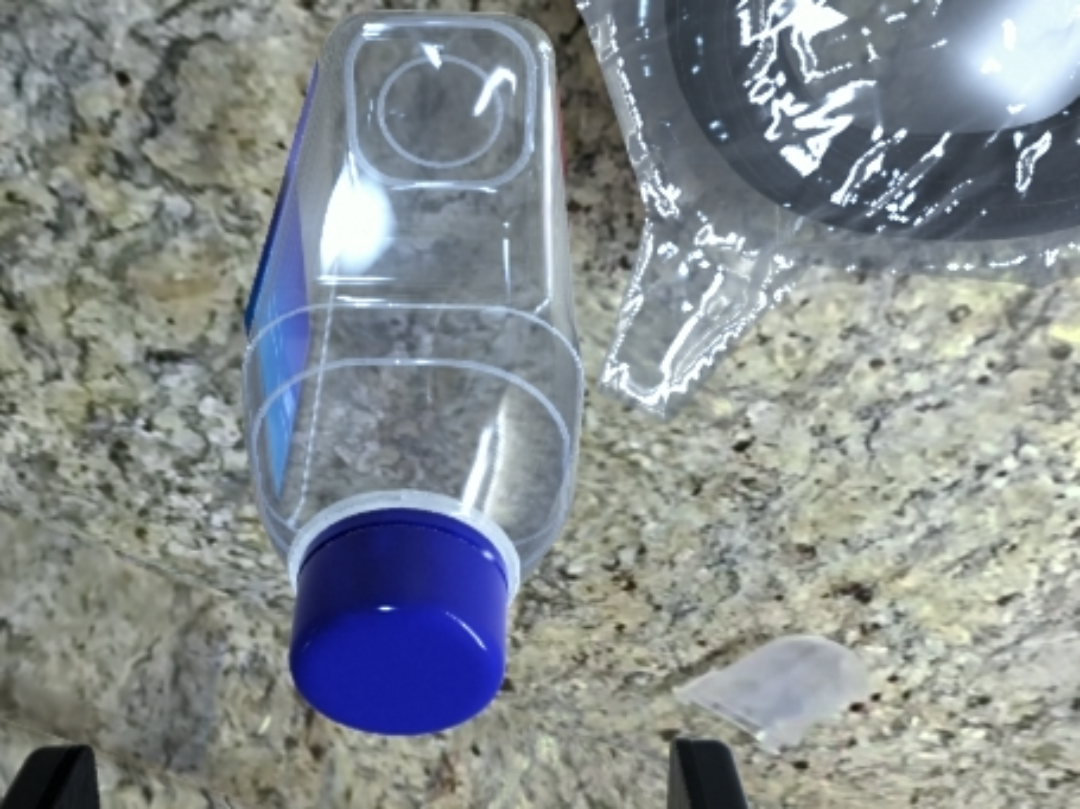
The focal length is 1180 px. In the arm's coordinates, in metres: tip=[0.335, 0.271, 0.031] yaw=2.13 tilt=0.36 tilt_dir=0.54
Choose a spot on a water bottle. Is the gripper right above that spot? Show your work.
Water bottle: at (442, 271)
Where the gripper would land: (409, 506)
Gap right in the picture: about 0.004 m
Gap up in the picture: about 0.012 m
Picture right, in the arm's axes = (cos(yaw), sin(yaw)) = (cos(2.13), sin(2.13)) = (-0.531, 0.848)
Picture up, in the arm's axes = (-sin(yaw), cos(yaw)) = (-0.848, -0.531)
Move = gap right * picture right + gap up * picture up = 0.004 * (-0.531, 0.848) + 0.012 * (-0.848, -0.531) = (-0.012, -0.003) m
Target = tip + move = (0.335, 0.271) + (-0.012, -0.003) = (0.323, 0.268) m
Length of the move = sqrt((-0.012)^2 + (-0.003)^2) = 0.012 m
Lined up (within 0.02 m)? 0.012 < 0.02, so yes
